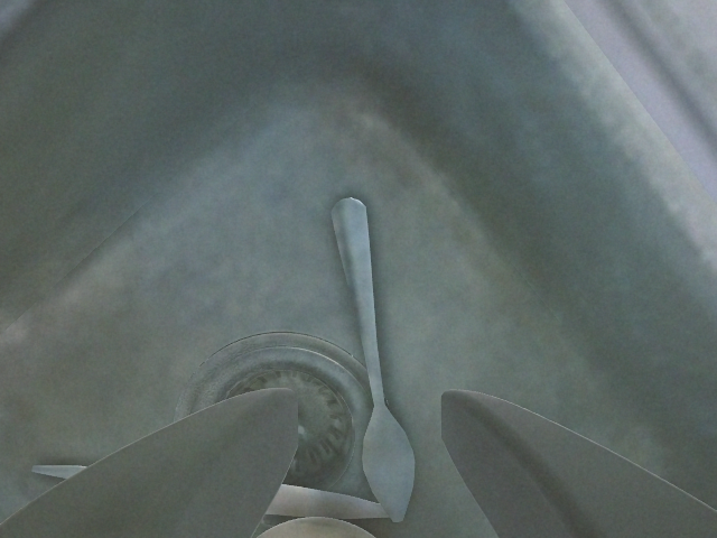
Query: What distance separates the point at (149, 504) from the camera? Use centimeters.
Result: Roughly 7.7cm.
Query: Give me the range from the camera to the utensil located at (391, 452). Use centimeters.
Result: It's about 38.3cm away.
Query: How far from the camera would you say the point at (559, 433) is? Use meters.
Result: Roughly 0.103m.
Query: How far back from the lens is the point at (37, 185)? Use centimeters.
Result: Close to 25.0cm.
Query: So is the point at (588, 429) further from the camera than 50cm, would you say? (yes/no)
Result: no
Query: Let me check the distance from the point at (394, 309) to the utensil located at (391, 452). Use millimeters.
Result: They're about 85mm apart.
